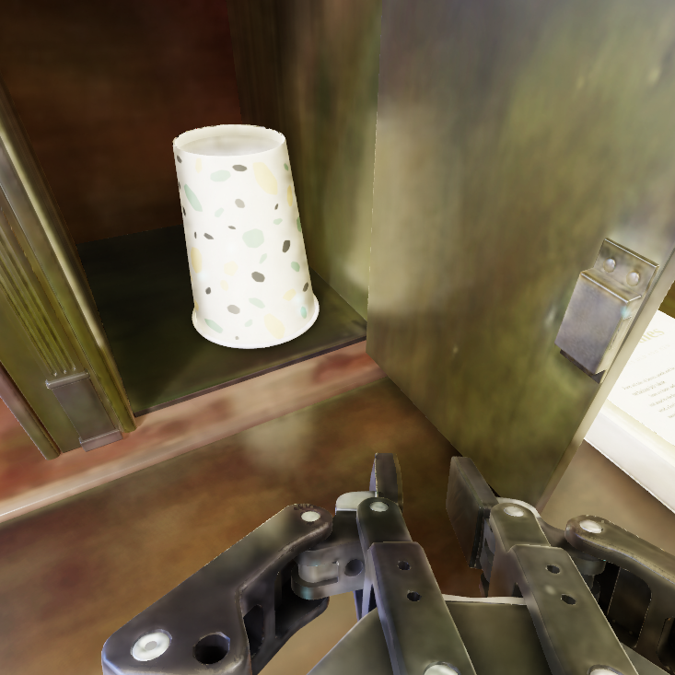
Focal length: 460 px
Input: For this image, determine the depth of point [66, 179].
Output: ~0.399 m
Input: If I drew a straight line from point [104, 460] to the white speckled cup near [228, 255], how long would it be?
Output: ~0.130 m
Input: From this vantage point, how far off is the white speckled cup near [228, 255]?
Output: ~0.274 m
